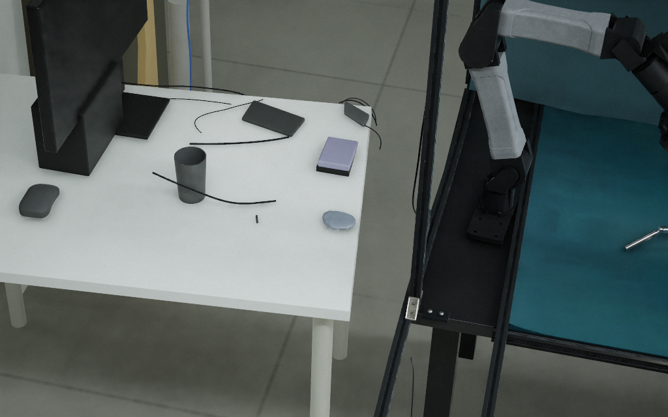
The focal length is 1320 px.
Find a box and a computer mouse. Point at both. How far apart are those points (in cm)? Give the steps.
Box: at (344, 153), depth: about 266.4 cm
Computer mouse: at (44, 199), depth: about 250.9 cm
Gap in the image plane: about 58.0 cm
Depth gap = 266.4 - 250.9 = 15.5 cm
Total distance = sqrt(gap in the image plane^2 + depth gap^2) = sqrt(58.0^2 + 15.5^2) = 60.0 cm
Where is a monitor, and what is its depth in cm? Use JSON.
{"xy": [79, 139], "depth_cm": 256.5}
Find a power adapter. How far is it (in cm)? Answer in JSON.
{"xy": [361, 119], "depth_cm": 279.1}
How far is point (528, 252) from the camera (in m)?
2.436
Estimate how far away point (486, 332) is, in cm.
230.7
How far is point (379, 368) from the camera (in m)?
3.229
